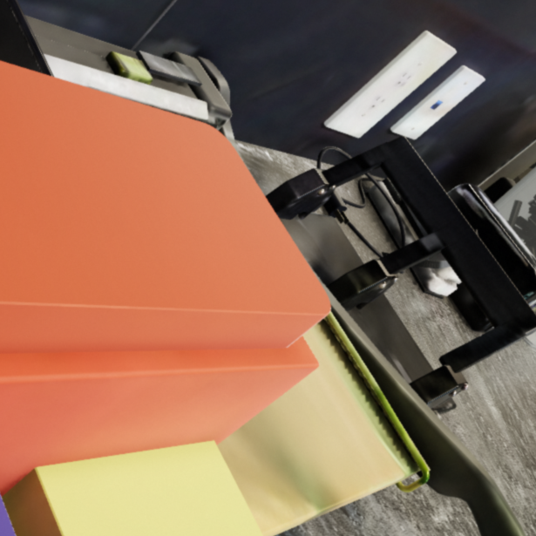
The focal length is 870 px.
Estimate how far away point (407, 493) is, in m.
0.703
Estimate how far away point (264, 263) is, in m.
0.266
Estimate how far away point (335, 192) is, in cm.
98.6
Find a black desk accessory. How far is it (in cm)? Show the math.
Pixel: (447, 240)
Edge pixels: (332, 166), (477, 363)
Size in the image = √((477 − 332)² + (363 − 166)²) = 245 px
True size ≈ 22.6 cm
Distance from the camera = focal length × true size / size in the image = 870 × 22.6 / 245 = 80.3 cm
